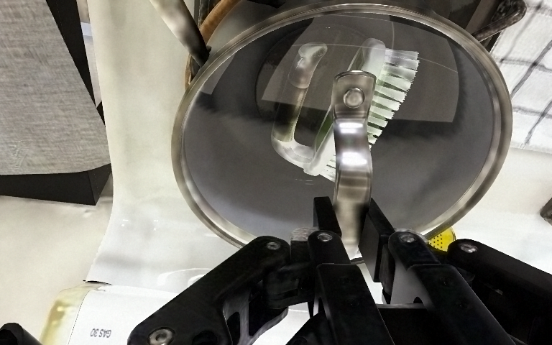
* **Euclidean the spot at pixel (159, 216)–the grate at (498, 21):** 339 mm.
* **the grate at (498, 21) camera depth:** 232 mm.
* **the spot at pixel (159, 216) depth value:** 383 mm.
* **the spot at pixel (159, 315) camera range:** 87 mm.
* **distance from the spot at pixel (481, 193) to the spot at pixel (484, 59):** 82 mm.
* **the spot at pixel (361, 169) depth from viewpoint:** 143 mm.
